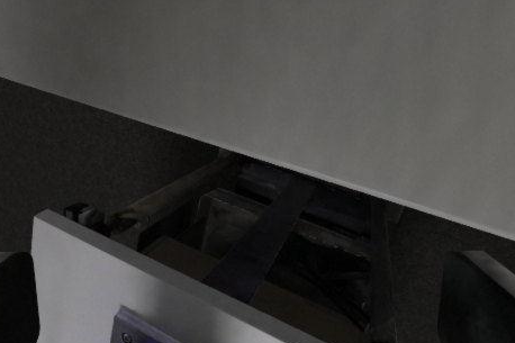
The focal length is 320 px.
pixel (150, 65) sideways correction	left by 0.060 m
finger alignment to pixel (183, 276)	left by 0.093 m, down by 0.221 m
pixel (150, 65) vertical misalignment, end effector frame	up by 0.050 m
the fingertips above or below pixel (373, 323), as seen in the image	above
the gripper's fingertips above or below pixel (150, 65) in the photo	below
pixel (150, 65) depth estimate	0.193 m
